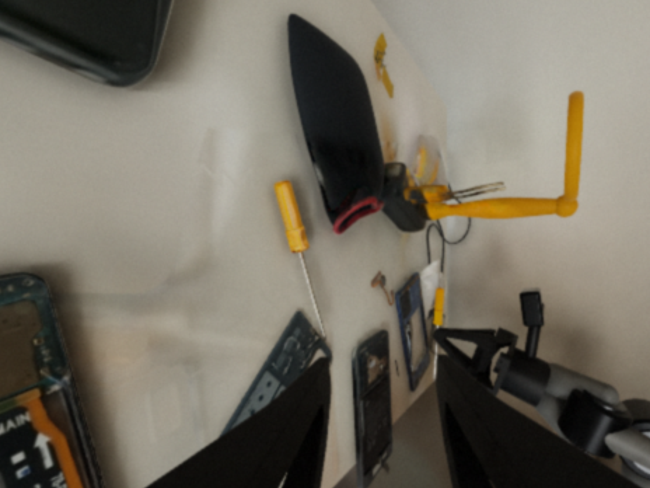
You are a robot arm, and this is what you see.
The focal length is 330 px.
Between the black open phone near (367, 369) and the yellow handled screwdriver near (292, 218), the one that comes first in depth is the yellow handled screwdriver.
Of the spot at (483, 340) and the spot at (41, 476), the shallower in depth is the spot at (41, 476).
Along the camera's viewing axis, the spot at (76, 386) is 158 mm out.
